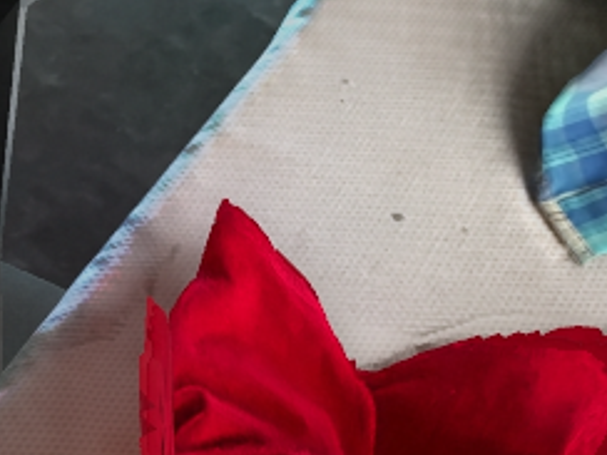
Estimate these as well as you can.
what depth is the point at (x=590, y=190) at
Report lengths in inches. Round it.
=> 21 inches
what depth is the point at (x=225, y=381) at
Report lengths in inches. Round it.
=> 15 inches
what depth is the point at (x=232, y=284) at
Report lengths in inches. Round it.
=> 16 inches
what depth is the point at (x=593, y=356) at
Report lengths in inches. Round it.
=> 19 inches
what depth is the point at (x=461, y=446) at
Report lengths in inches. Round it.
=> 17 inches
